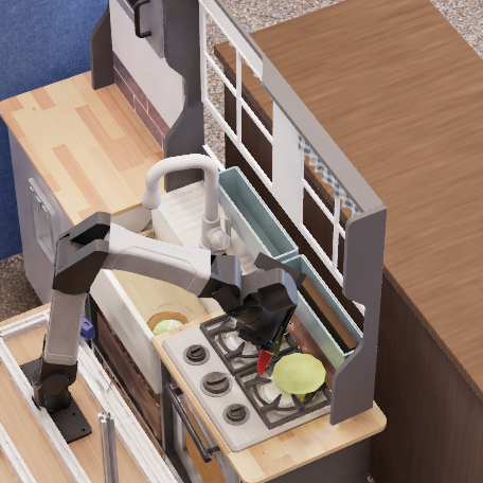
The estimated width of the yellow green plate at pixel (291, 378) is 0.09 metres.
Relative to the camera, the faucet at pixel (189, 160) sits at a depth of 3.80 metres.
